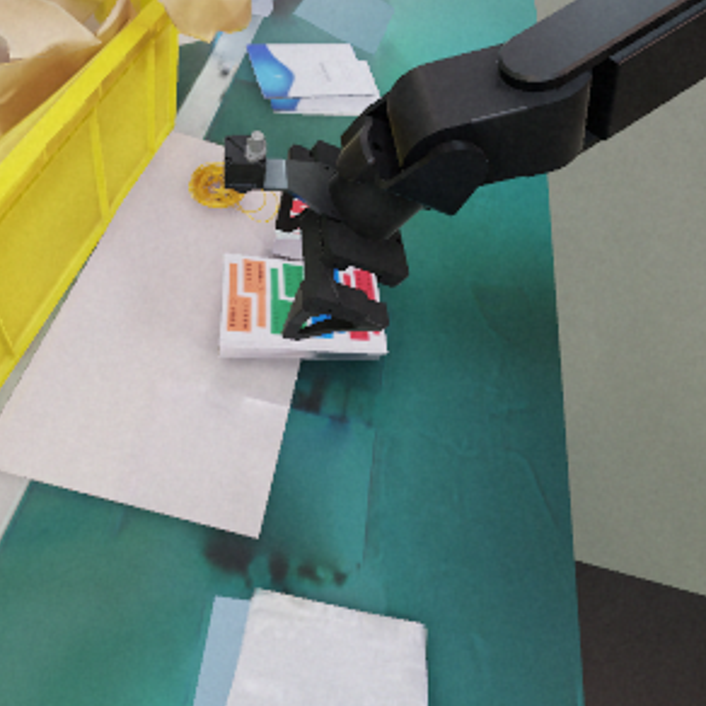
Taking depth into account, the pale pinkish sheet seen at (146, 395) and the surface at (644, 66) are 15.8 inches apart.
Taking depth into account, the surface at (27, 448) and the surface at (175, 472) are 4.1 inches apart.
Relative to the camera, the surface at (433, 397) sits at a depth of 21.5 inches.
